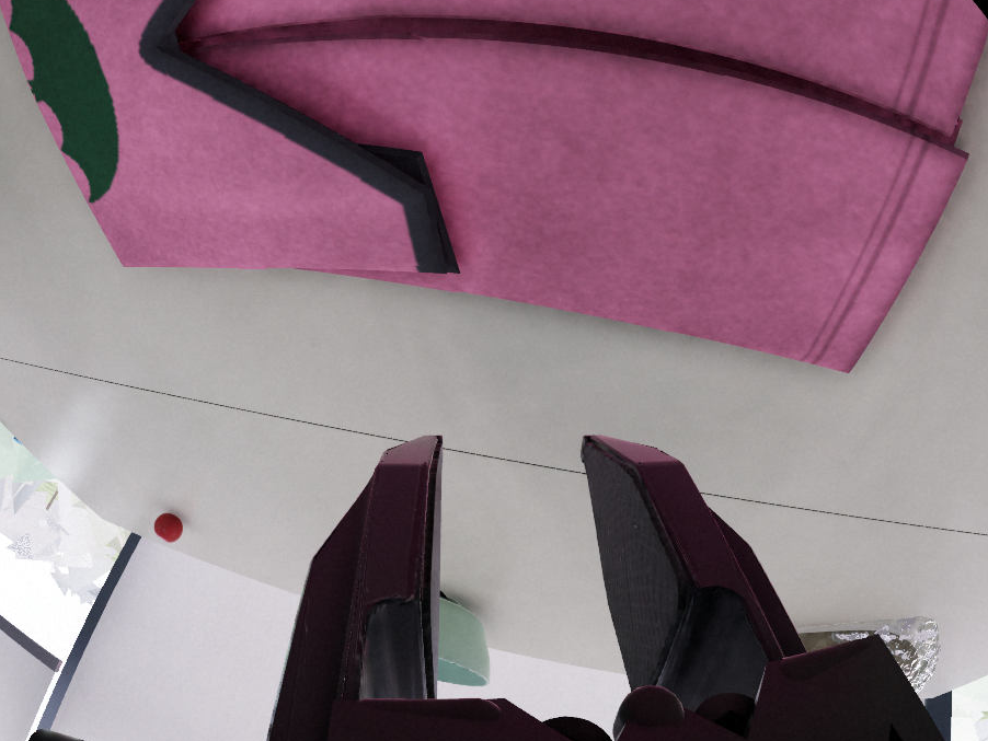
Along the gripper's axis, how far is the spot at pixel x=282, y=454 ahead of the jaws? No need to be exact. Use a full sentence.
The along-axis distance from the fingertips to the spot at pixel x=282, y=454 works out to 7 inches.
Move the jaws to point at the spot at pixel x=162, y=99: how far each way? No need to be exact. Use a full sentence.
To line the gripper up with the spot at pixel x=162, y=99, it should move 4 inches to the left and 3 inches up.
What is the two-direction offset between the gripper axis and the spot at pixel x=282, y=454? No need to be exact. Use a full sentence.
The alignment correction needed for the spot at pixel x=282, y=454 in the gripper's frame is 5 inches to the left and 5 inches down.
